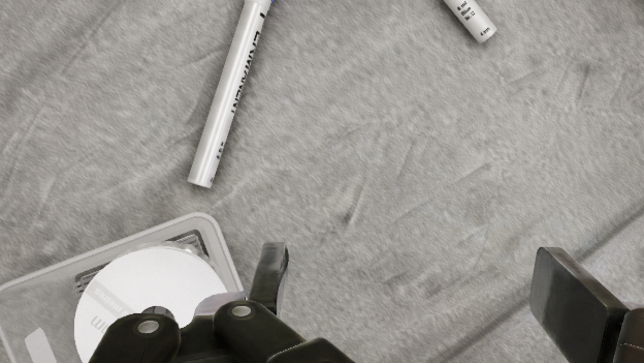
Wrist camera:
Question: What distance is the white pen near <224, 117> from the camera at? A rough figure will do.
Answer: 31 centimetres

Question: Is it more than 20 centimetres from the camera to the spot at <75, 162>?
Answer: Yep

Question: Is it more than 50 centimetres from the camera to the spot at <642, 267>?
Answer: Nope

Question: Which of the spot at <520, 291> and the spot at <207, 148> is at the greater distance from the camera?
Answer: The spot at <520, 291>

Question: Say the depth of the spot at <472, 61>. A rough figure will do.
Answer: 35 centimetres

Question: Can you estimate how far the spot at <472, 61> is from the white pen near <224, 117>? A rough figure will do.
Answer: 17 centimetres

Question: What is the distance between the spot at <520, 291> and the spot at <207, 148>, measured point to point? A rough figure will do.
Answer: 23 centimetres

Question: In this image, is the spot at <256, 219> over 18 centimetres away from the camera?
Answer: Yep

